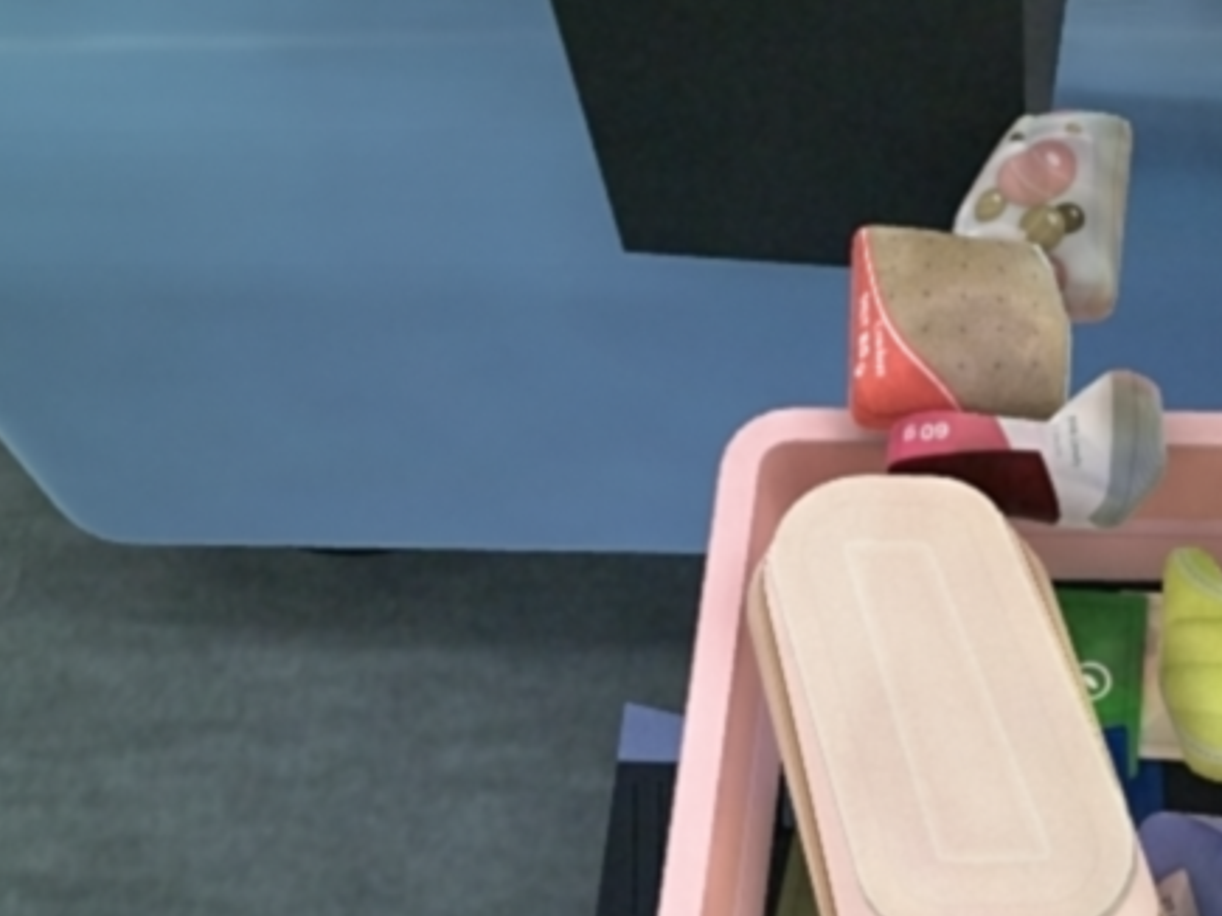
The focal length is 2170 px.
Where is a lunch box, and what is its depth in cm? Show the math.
Location: (970, 681)
Edges: (795, 813), (1103, 736)
Span in the image = sqrt((1103 - 795)^2 + (813 - 736)^2) = 317 px
Physical span ≈ 8.2 cm
Depth = focal length * physical span / span in the image = 2170 * 8.2 / 317 = 56.1 cm
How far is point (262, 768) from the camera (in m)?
1.09
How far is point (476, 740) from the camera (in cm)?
108.4
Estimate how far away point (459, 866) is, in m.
1.05
